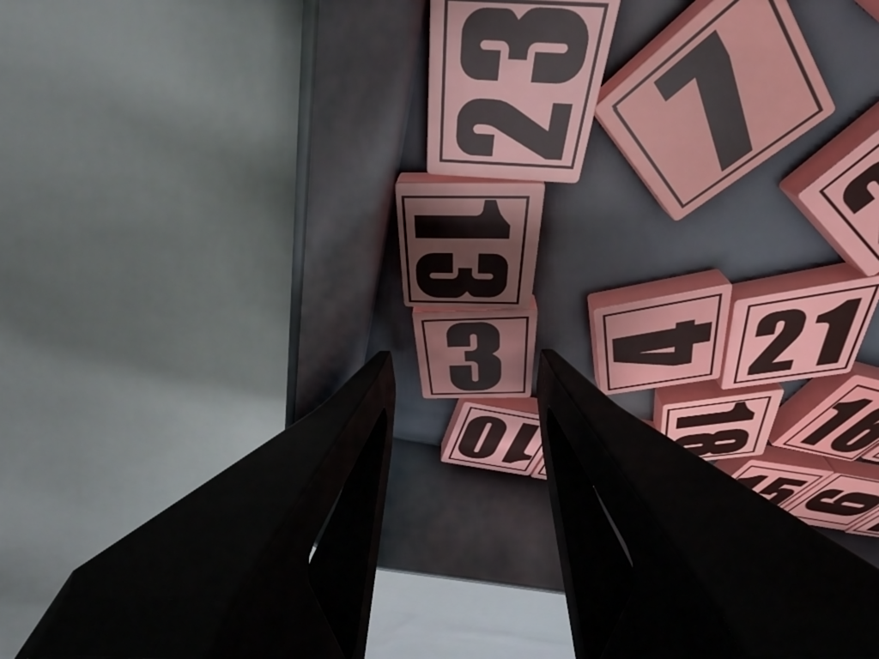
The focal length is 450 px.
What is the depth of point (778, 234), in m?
0.099
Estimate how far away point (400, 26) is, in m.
0.072
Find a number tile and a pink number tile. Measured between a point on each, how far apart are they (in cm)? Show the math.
Number tile: pixel (678, 344), depth ≈ 11.0 cm
Pink number tile: pixel (480, 353), depth ≈ 11.5 cm
Gap in the image plane ≈ 4.8 cm
Depth gap = 11.5 - 11.0 = 0.5 cm
Distance = √(gap in the image plane² + depth gap²) = √(4.8² + 0.5²) = 4.8 cm
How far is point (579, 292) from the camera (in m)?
0.110
